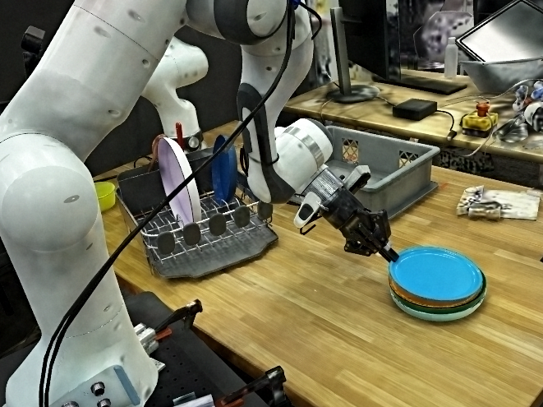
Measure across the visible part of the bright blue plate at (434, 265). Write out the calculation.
Physical size ~ 17.6 cm
Edge pixels: (389, 264), (482, 283)
Size in the image = sqrt((482 - 389)**2 + (283 - 264)**2) = 95 px
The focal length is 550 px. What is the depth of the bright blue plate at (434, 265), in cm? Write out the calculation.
Depth = focal length * physical size / size in the image = 550 * 17.6 / 95 = 101.9 cm
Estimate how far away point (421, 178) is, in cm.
143.8
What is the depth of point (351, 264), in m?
1.231
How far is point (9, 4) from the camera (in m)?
1.649
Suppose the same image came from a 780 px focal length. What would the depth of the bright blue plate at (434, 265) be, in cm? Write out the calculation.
Depth = focal length * physical size / size in the image = 780 * 17.6 / 95 = 144.5 cm
